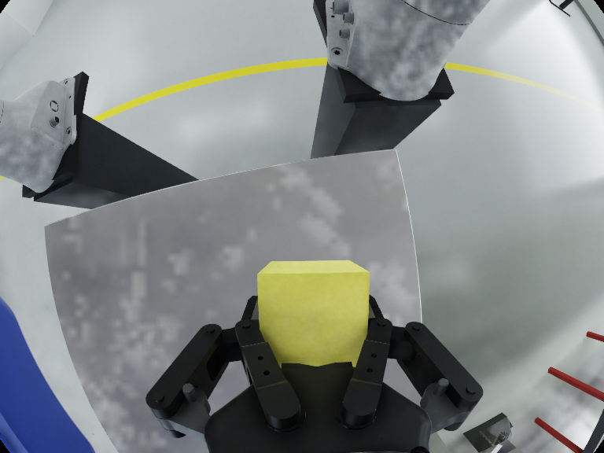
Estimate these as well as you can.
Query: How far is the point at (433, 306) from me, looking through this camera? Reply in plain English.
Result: Around 110.0 cm.
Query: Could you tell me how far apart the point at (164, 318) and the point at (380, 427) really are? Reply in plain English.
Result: Best guess: 31.3 cm.
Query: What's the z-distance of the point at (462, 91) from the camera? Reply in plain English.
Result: It's about 114.4 cm away.
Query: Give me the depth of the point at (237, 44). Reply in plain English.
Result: Approximately 112.5 cm.
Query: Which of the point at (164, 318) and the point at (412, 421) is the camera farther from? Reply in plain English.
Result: It's the point at (164, 318).
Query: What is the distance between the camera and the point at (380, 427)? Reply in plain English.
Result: Approximately 6.6 cm.
